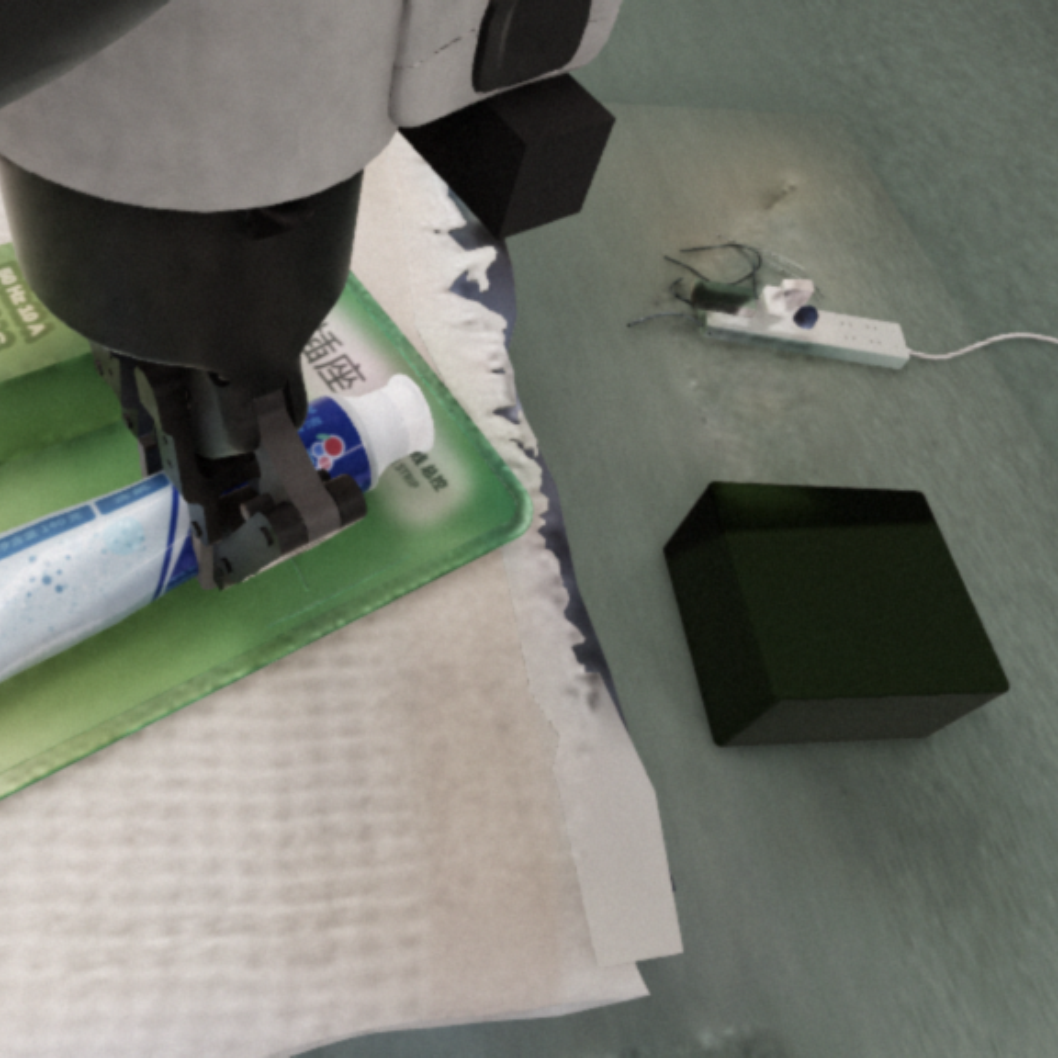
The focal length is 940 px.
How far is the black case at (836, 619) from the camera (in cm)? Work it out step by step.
Real span ≈ 31.0 cm
Edges: (830, 486), (842, 741)
Apparent span = √((842 − 830)² + (741 − 486)²) = 255 px
Distance from the camera = focal length × real span / apparent span = 940 × 31.0 / 255 = 114.3 cm
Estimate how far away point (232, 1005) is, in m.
0.27
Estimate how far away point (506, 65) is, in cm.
18.8
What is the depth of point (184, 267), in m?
0.18
